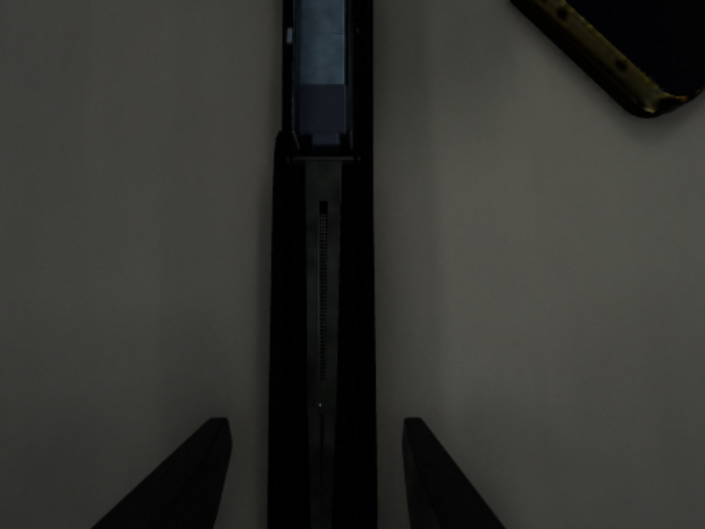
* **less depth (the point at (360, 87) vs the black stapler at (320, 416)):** black stapler at (320, 416)
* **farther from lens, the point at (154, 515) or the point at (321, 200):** point at (321, 200)
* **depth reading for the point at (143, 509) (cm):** 6.4
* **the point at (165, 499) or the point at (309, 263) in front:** point at (165, 499)
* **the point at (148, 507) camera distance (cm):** 6.5
